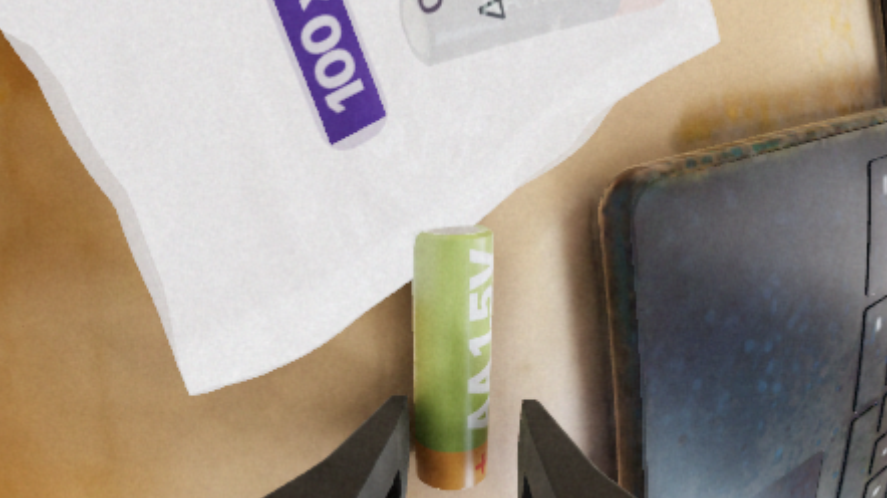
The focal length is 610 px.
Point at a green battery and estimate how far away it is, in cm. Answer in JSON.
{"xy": [466, 336], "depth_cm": 10.4}
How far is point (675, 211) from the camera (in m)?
0.114
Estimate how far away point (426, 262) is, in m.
0.102
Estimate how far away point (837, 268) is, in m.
0.138
